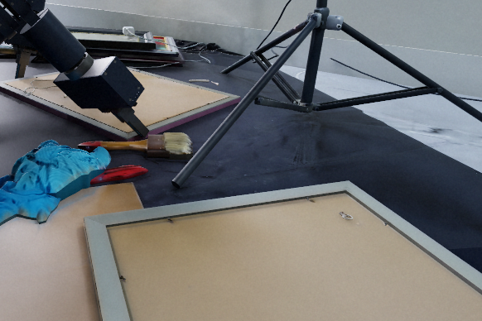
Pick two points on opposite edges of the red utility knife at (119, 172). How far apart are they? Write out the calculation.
Actual span: about 8.5 cm
Endpoints: (95, 177), (147, 168)
Span in pixels = sqrt((147 - 95)^2 + (177 - 168)^2) = 53 px
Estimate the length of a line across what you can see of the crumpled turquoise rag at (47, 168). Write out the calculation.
Actual span: about 12.5 cm
Endpoints: (14, 164), (97, 176)
Span in pixels = sqrt((97 - 14)^2 + (176 - 164)^2) = 84 px
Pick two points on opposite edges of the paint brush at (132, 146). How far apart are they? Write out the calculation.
Actual span: about 20.1 cm
Endpoints: (78, 146), (192, 146)
Span in pixels = 192 - 78 = 114 px
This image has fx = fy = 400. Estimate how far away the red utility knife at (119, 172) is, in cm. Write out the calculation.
Depth = focal length * actual span / span in pixels = 400 * 8.5 / 53 = 64.2 cm
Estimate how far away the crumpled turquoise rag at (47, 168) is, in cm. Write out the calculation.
Depth = focal length * actual span / span in pixels = 400 * 12.5 / 84 = 59.5 cm
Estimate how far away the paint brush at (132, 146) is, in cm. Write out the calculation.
Depth = focal length * actual span / span in pixels = 400 * 20.1 / 114 = 70.5 cm
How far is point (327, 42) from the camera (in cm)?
139.5
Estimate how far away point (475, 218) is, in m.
0.58
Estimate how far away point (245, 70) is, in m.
1.37
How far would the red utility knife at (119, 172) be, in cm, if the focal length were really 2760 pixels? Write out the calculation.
Depth = focal length * actual span / span in pixels = 2760 * 8.5 / 53 = 442.6 cm
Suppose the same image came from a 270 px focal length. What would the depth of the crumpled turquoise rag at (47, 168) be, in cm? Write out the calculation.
Depth = focal length * actual span / span in pixels = 270 * 12.5 / 84 = 40.2 cm
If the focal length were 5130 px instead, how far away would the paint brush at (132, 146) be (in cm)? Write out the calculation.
Depth = focal length * actual span / span in pixels = 5130 * 20.1 / 114 = 904.5 cm
